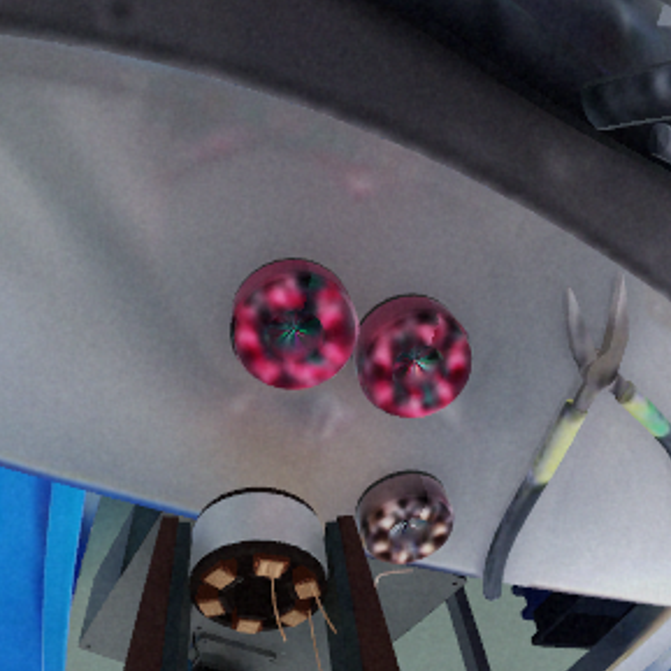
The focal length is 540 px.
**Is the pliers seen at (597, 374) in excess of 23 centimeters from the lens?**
no

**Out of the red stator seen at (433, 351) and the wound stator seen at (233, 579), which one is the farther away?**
the red stator

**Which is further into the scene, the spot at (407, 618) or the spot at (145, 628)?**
the spot at (407, 618)

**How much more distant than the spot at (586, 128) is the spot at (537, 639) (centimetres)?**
76.4 centimeters

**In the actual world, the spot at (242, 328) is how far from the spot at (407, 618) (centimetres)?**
96.2 centimeters

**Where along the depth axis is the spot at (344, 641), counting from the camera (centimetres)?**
9.9 centimeters

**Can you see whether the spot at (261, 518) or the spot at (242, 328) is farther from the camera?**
the spot at (242, 328)

